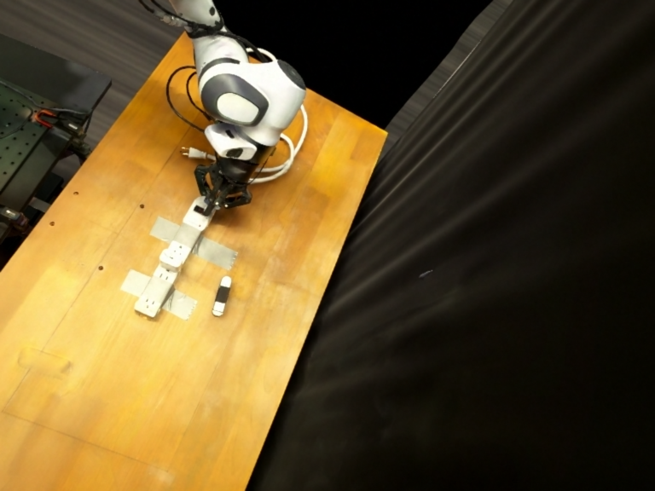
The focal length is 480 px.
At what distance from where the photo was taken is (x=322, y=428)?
2.599 feet

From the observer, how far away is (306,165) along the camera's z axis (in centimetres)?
120.7

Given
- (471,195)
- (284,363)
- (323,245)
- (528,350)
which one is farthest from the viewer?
(323,245)

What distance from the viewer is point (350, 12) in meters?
1.094

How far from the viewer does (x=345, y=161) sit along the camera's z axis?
125.0 centimetres

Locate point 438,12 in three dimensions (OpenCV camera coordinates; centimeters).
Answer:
(23.7, -49.7, 101.4)

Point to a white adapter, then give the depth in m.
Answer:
[170,257], 0.948 m

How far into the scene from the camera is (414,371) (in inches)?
23.00

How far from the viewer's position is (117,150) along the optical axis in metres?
1.061

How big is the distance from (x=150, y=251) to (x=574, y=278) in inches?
33.36

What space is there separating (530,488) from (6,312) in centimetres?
92.3

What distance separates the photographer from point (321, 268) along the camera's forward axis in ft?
3.680

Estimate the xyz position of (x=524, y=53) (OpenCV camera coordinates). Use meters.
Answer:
(0.307, -0.299, 0.739)

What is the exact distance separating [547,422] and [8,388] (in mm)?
890

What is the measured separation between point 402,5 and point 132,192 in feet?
2.350

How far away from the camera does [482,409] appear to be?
43.5 cm

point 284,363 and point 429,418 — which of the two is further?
point 284,363

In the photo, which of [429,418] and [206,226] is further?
[206,226]
